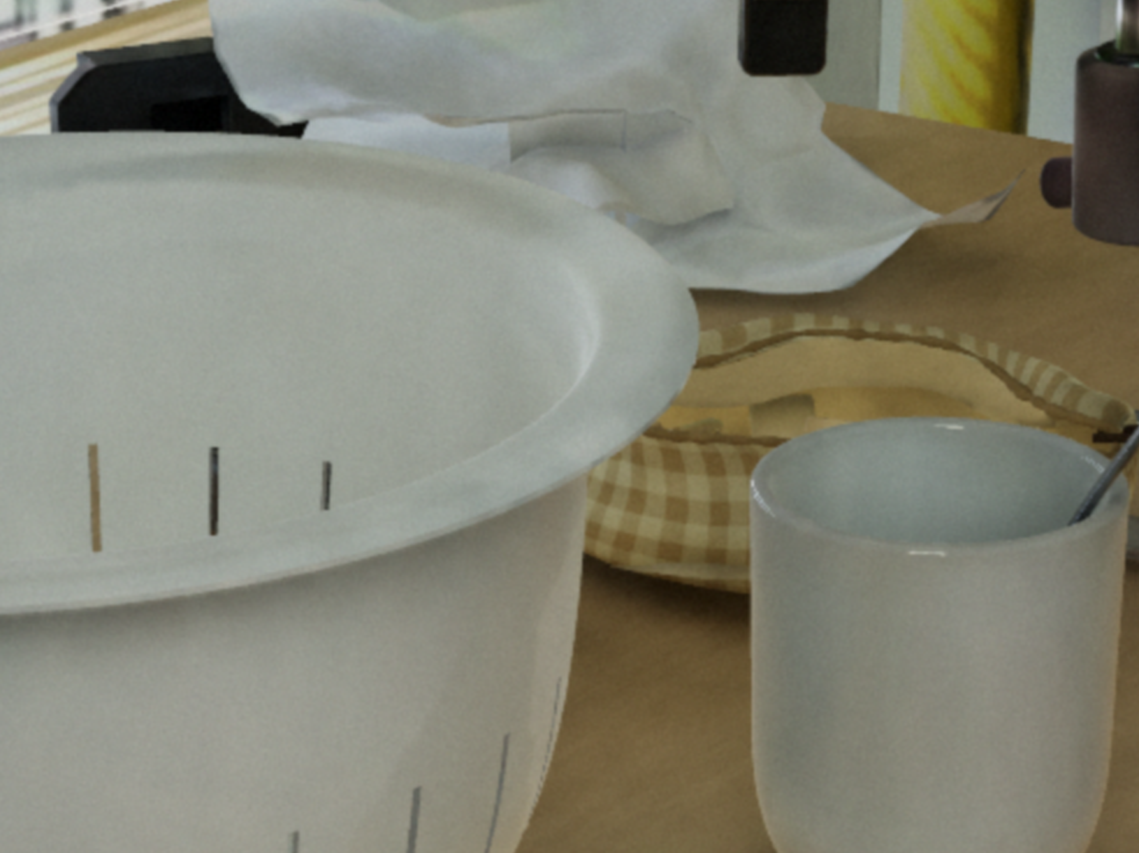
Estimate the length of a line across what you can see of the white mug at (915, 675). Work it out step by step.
True span ≈ 7.9 cm
Edges: (751, 675), (1115, 675)
Apparent span = 1115 - 751 = 364 px
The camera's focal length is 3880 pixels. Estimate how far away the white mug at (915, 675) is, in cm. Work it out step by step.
Distance from the camera = focal length × true span / apparent span = 3880 × 7.9 / 364 = 84.2 cm
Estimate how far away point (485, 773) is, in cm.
74.3
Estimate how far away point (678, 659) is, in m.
1.010
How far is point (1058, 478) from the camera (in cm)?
87.4
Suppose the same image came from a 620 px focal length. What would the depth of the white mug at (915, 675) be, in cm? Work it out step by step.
Distance from the camera = focal length × true span / apparent span = 620 × 7.9 / 364 = 13.5 cm
